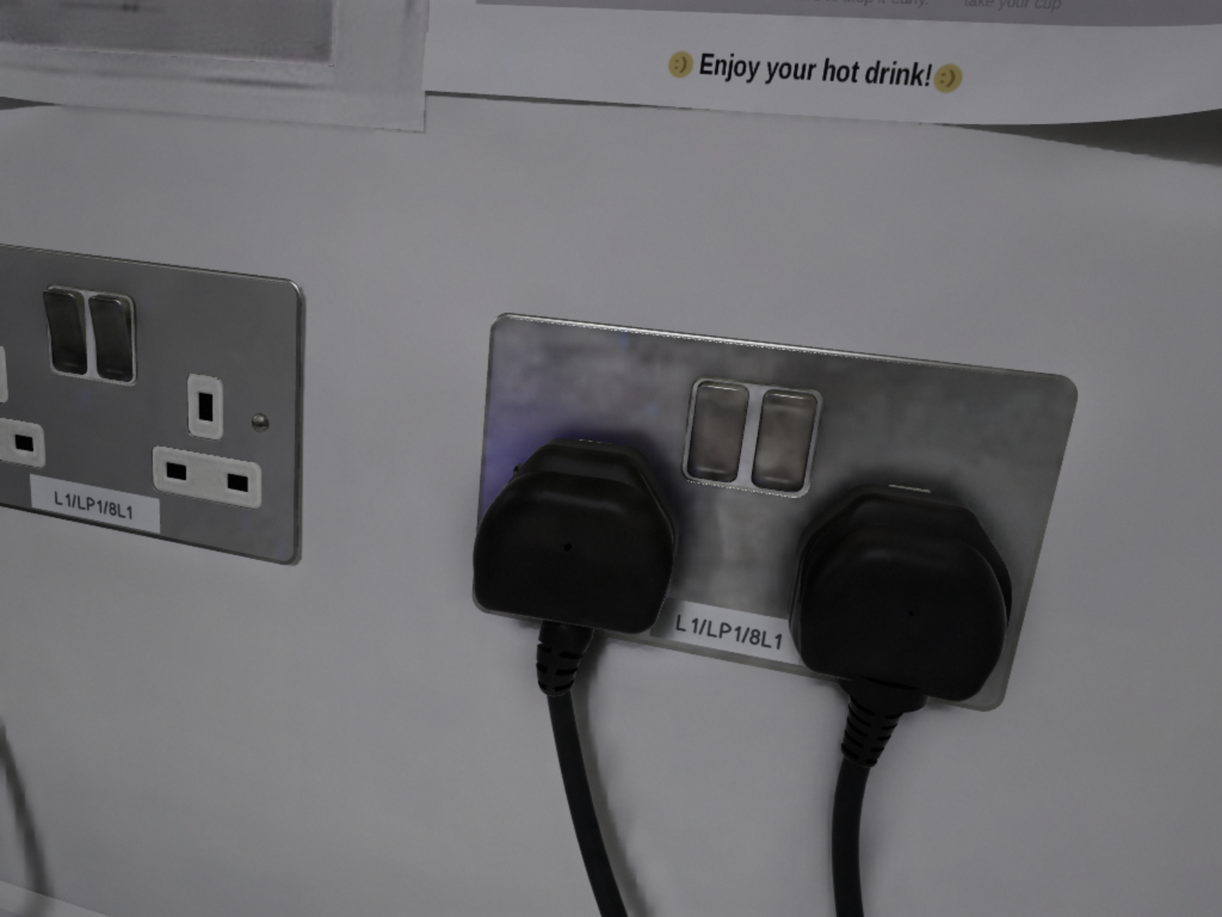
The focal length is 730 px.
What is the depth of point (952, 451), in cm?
17.7
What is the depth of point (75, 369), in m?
0.229
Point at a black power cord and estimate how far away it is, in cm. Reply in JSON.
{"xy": [841, 828], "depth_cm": 18.5}
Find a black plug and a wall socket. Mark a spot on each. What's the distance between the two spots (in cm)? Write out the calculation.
Black plug: pixel (594, 512), depth ≈ 17.6 cm
Wall socket: pixel (203, 357), depth ≈ 21.9 cm
Difference across the image ≈ 12.6 cm
Depth difference = 21.9 − 17.6 = 4.3 cm
Distance = √(difference across the image² + depth difference²) = √(12.6² + 4.3²) = 13.3 cm
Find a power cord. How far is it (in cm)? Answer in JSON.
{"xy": [591, 844], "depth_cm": 20.0}
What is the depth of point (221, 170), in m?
0.208
